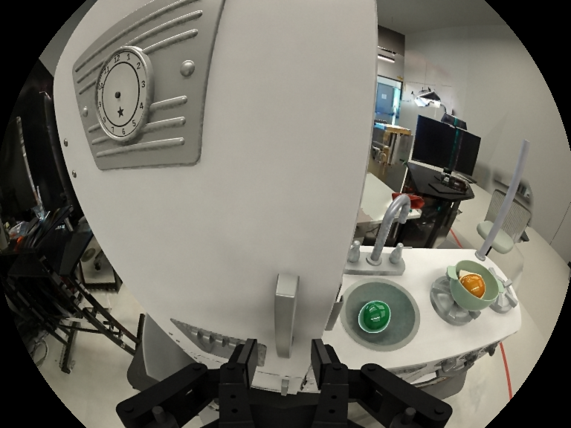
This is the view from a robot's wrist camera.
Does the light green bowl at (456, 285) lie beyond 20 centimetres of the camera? Yep
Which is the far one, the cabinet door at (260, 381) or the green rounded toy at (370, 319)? The cabinet door
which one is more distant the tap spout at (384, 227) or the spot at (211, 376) The tap spout at (384, 227)
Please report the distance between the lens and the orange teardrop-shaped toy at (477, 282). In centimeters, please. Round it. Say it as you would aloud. Twenty-three centimetres
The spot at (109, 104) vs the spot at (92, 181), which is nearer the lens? The spot at (109, 104)
